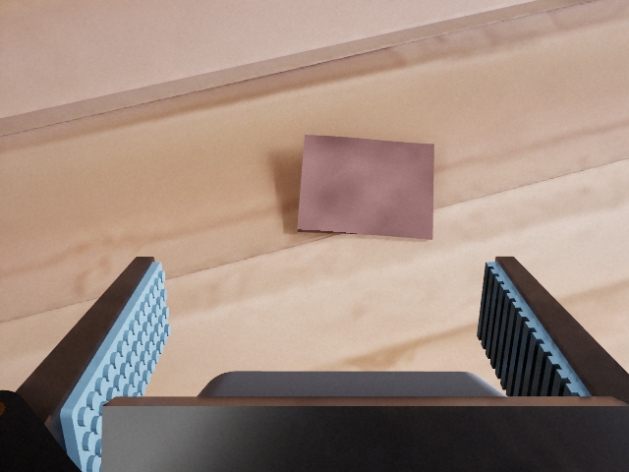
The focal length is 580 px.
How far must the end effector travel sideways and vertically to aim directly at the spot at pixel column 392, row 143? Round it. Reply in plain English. The end effector points straight at the spot at pixel column 392, row 143 after shifting 0.04 m right and 0.01 m up.
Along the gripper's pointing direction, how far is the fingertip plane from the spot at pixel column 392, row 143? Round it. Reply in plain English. The forward distance from the fingertips along the tool axis to the spot at pixel column 392, row 143 is 0.14 m.
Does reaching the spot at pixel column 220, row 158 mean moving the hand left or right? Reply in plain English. Compared with the jaws, the spot at pixel column 220, row 158 is off to the left.
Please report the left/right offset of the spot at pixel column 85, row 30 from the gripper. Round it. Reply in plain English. Taken left-right from the claw, the spot at pixel column 85, row 30 is located 0.14 m left.
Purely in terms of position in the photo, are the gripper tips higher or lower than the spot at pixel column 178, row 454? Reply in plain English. In the photo, the gripper tips appear higher than the spot at pixel column 178, row 454.
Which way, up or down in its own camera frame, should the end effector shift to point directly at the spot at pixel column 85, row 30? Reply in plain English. Pointing the TCP at the spot at pixel column 85, row 30 means moving it in the image up.
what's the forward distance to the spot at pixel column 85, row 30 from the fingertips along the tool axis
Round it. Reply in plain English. The fingertips would draw even with the spot at pixel column 85, row 30 after a forward move of 0.21 m.
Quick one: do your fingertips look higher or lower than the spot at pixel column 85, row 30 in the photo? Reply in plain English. The fingertips are lower in the photo.
